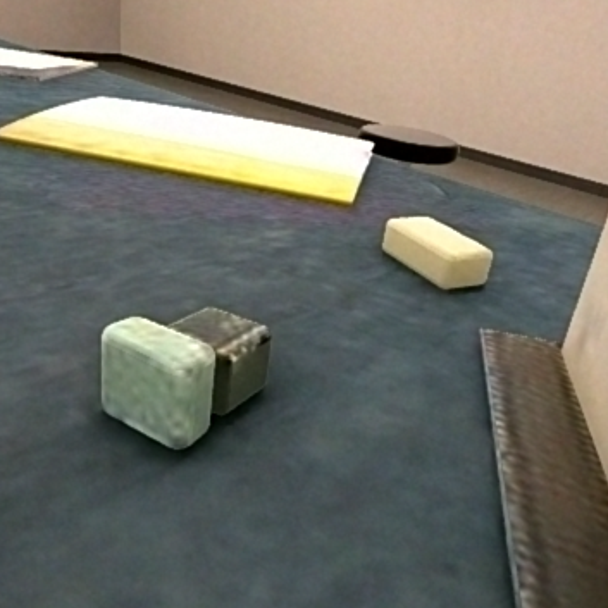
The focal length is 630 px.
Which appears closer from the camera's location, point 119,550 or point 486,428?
point 119,550

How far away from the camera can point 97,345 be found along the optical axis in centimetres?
18.1

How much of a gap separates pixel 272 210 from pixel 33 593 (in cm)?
22.9

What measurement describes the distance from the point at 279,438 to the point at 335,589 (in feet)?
0.144

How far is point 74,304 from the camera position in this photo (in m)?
0.201

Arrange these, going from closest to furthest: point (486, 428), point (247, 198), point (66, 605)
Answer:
point (66, 605)
point (486, 428)
point (247, 198)

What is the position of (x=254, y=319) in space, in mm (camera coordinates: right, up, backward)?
(-16, -5, -208)

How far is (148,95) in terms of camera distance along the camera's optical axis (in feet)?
1.874

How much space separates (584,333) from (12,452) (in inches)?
6.16

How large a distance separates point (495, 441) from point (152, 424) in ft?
0.275

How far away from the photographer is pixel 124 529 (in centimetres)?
12.3

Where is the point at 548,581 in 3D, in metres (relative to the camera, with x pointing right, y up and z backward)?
(0.047, -0.053, -0.120)

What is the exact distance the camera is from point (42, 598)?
0.108 m

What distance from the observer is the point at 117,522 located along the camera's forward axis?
124 millimetres

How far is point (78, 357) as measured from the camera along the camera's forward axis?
17.4 centimetres

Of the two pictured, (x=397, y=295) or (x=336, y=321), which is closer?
(x=336, y=321)

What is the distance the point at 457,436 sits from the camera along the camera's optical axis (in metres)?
0.163
